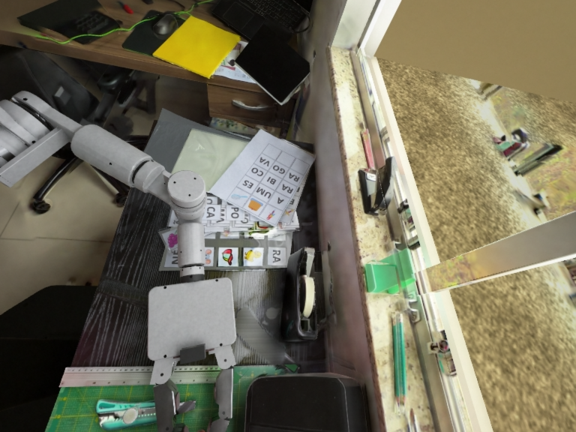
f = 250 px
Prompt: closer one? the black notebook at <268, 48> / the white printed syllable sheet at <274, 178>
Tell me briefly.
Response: Should be the white printed syllable sheet.

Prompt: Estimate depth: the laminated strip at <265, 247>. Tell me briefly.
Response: 65.2 centimetres or so.

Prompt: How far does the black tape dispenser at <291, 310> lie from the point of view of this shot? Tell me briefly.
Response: Approximately 54.0 centimetres.

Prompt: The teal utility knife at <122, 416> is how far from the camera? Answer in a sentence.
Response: Its depth is about 43.9 centimetres.

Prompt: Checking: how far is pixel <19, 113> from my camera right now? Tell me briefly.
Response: Close to 42.8 centimetres.

